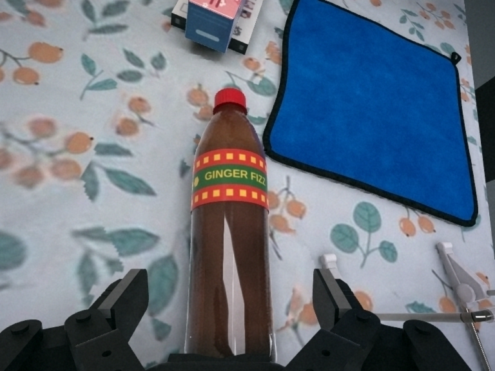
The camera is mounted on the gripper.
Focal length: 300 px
- pre-approach fingertip alignment for the soda bottle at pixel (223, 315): left by 6mm, then down by 37mm
- the spot at pixel (281, 4) separation from fingertips: 416mm
- forward reach from the fingertips to the blue towel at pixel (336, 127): 216mm
